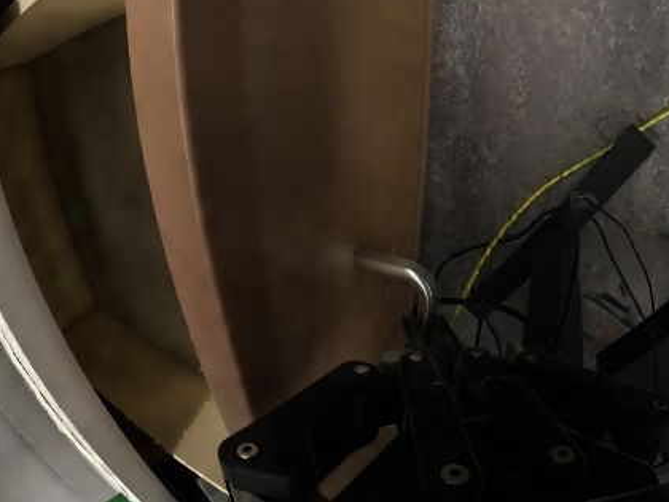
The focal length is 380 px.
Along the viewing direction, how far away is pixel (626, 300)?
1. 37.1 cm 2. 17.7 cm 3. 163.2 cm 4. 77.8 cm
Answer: 4. 77.8 cm
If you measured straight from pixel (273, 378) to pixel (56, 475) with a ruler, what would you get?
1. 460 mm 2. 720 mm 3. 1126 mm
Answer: 3. 1126 mm
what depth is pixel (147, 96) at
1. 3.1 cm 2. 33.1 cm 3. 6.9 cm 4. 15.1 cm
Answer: 3. 6.9 cm
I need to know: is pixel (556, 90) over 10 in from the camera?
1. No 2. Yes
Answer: 2. Yes
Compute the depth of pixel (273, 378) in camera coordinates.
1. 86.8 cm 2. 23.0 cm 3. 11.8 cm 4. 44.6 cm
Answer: 3. 11.8 cm
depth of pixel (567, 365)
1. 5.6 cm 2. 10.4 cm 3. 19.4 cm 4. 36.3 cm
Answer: 2. 10.4 cm
